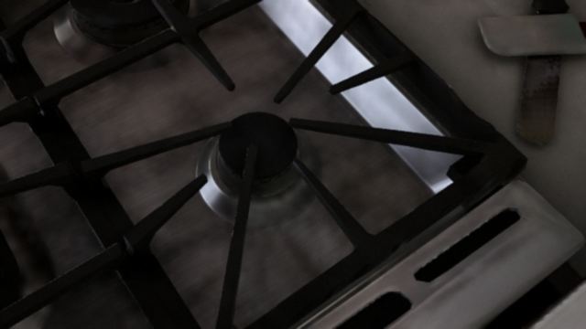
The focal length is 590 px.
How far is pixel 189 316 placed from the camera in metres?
0.400

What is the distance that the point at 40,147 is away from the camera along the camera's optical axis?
0.523 meters

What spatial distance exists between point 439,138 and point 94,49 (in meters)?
0.341

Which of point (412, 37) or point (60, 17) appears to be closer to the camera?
point (412, 37)

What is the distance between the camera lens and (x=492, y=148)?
44.2 centimetres

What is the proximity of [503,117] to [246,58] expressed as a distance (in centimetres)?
24.7

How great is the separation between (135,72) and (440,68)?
0.289 metres

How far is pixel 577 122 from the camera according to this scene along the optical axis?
0.516m

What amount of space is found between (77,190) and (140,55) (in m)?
0.124

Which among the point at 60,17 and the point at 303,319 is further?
the point at 60,17

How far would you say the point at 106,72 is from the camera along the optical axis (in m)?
0.476

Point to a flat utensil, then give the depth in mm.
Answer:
[559,36], 550 mm

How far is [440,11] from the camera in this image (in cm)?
58.2

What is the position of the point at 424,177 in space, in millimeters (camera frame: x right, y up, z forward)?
(114, -12, 513)

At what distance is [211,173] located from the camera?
498 millimetres

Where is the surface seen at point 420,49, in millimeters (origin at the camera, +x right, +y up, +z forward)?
(120, 108, 555)

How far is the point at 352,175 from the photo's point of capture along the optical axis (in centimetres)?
51.7

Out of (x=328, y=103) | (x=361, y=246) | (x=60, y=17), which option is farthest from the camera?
(x=60, y=17)
